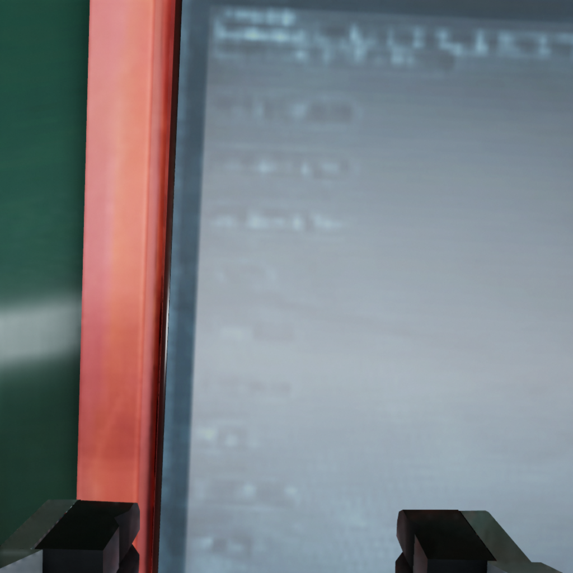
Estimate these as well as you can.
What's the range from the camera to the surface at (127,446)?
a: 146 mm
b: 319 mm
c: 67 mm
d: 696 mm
a

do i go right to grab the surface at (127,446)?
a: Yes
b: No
b

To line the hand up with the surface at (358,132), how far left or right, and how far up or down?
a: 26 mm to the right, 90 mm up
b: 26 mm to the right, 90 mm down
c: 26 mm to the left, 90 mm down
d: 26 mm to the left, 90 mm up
a

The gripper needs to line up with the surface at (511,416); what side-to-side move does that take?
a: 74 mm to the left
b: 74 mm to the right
b

